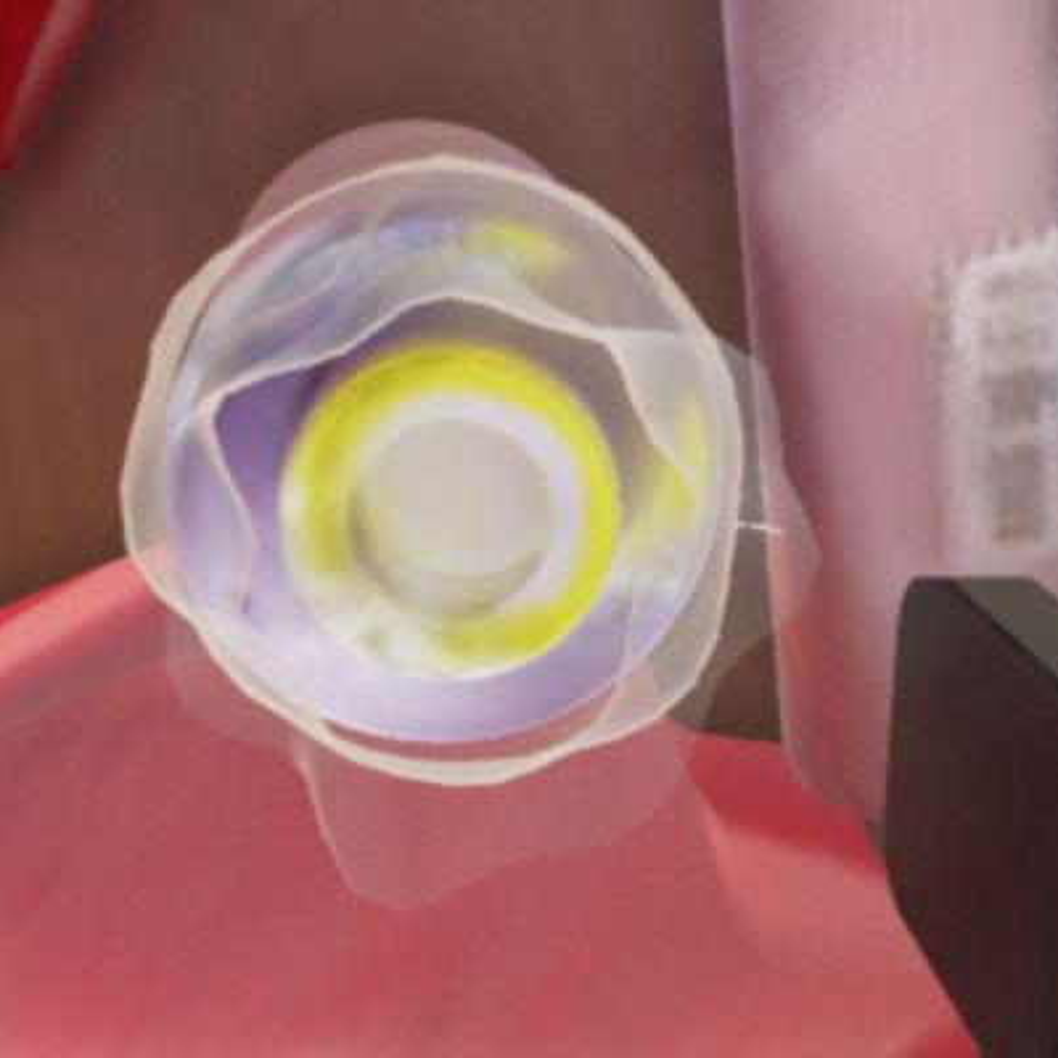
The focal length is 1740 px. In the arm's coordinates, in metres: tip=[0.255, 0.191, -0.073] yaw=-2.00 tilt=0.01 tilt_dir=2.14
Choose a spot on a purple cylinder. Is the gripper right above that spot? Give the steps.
Purple cylinder: pixel (554, 559)
Going straight down, the gripper lands at: (323, 619)
Gap right in the image: about 0.018 m
Gap up in the image: about 0.005 m
Image right, in the arm's axes = (cos(yaw), sin(yaw)) = (cos(-2.00), sin(-2.00)) = (-0.416, -0.909)
Image up, in the arm's axes = (-sin(yaw), cos(yaw)) = (0.909, -0.416)
Move = gap right * image right + gap up * image up = 0.018 * (-0.416, -0.909) + 0.005 * (0.909, -0.416) = (-0.003, -0.018) m
Goal = tip + move = (0.255, 0.191) + (-0.003, -0.018) = (0.252, 0.173) m
Distance to move = sqrt((-0.003)^2 + (-0.018)^2) = 0.018 m
Lined up (within 0.02 m)? 0.018 < 0.02, so yes
